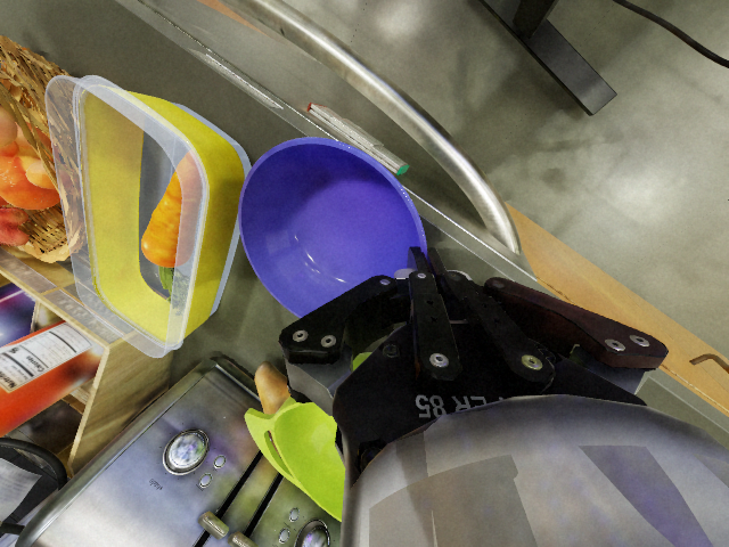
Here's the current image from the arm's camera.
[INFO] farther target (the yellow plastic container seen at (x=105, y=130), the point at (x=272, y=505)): The point at (x=272, y=505).
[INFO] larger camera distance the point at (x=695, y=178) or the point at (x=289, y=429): The point at (x=695, y=178).
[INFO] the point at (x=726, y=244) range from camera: 0.790 metres.
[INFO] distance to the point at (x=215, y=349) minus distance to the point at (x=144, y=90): 0.141 metres.
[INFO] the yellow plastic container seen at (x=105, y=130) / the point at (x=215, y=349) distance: 0.272 metres.
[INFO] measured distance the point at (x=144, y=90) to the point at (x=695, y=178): 1.253 metres.
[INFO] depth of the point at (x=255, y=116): 0.204 metres.
